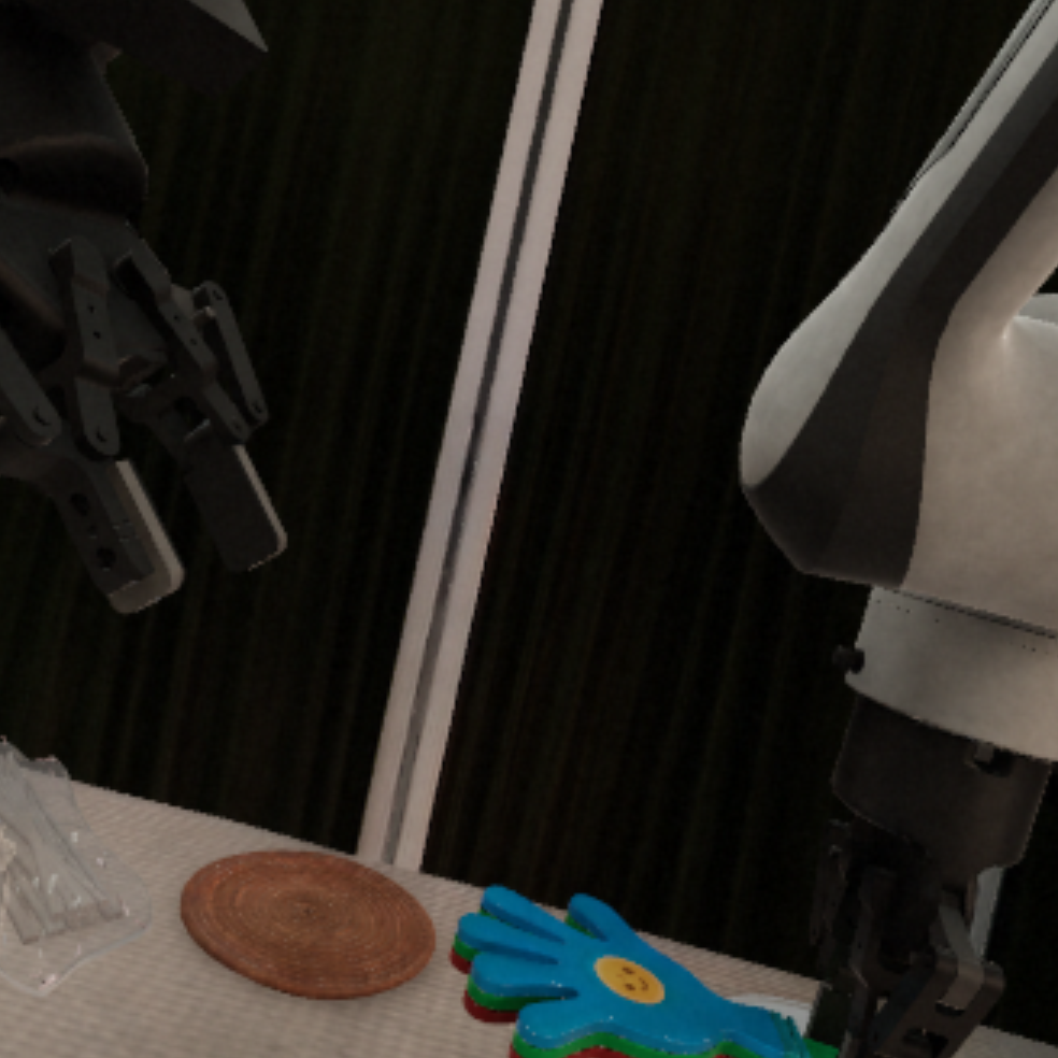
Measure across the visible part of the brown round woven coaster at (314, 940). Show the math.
True span ≈ 15.9 cm
Edge pixels: (181, 913), (434, 936)
Apparent span = √((434 − 181)² + (936 − 913)²) = 254 px
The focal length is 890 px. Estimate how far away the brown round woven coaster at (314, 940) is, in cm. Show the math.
Depth = focal length × true span / apparent span = 890 × 15.9 / 254 = 55.7 cm
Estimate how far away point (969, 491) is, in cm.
25.7
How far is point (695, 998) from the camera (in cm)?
40.3
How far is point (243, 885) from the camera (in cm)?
58.4
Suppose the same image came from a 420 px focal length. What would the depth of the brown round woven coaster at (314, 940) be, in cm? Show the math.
Depth = focal length × true span / apparent span = 420 × 15.9 / 254 = 26.3 cm
